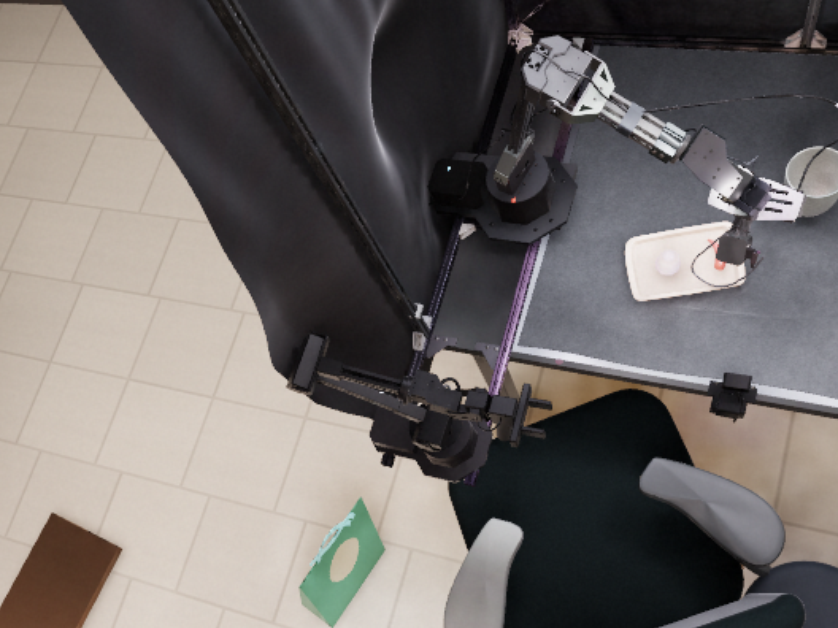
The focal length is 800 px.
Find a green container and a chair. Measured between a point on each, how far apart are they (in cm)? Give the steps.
Green container: pixel (364, 543), depth ≈ 217.1 cm
Chair: pixel (653, 597), depth ≈ 158.3 cm
Offset across the image ≈ 61.4 cm
Depth offset = 217.1 - 158.3 = 58.8 cm
Total distance = √(offset across the image² + depth offset²) = √(61.4² + 58.8²) = 85.0 cm
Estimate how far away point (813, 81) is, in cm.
159.2
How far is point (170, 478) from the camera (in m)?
2.59
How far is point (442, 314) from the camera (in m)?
1.65
